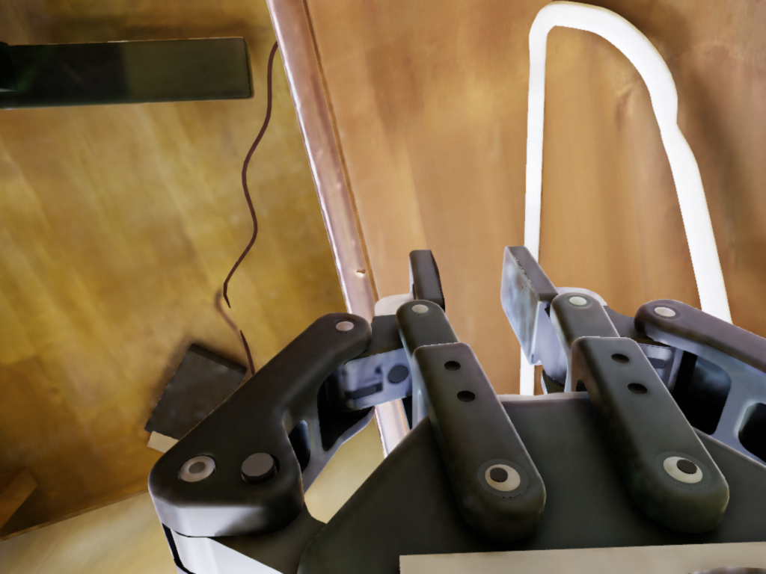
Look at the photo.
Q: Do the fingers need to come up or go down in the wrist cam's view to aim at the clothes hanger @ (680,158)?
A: up
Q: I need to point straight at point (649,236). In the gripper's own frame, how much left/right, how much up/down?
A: right 11 cm, then down 2 cm
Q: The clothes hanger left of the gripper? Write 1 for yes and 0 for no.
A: 0
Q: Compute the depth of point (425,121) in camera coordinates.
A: 24 cm
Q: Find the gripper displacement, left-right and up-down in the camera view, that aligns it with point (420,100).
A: left 1 cm, then up 4 cm
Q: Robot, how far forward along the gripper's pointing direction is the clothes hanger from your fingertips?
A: 8 cm
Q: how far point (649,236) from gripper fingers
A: 14 cm
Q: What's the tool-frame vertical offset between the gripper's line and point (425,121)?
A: up 4 cm
